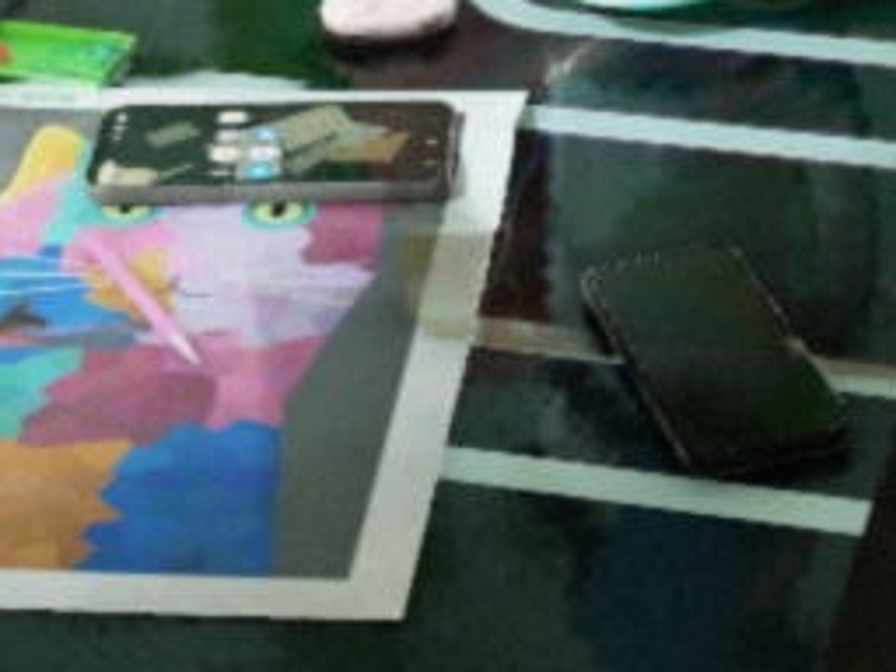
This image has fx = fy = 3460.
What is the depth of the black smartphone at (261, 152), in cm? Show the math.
True size ≈ 16.6 cm
Endpoints: (91, 156), (454, 149)
Apparent size = √((454 − 91)² + (156 − 149)²) = 363 px
Distance = focal length × true size / apparent size = 3460 × 16.6 / 363 = 158.2 cm
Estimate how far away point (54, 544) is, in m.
1.342
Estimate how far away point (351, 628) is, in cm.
129.1
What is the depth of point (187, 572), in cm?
132.3
